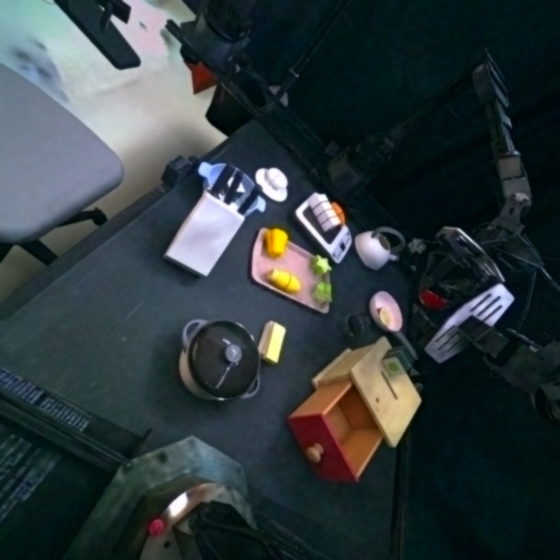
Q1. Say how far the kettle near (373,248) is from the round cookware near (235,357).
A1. About 59.1 cm

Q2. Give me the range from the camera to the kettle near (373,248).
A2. About 87.0 cm

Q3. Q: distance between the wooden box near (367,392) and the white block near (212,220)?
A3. About 39.7 cm

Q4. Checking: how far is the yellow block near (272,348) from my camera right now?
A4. About 54.1 cm

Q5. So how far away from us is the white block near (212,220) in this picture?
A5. About 47.0 cm

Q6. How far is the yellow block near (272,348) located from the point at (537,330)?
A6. About 56.7 cm

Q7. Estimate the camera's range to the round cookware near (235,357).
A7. About 42.9 cm

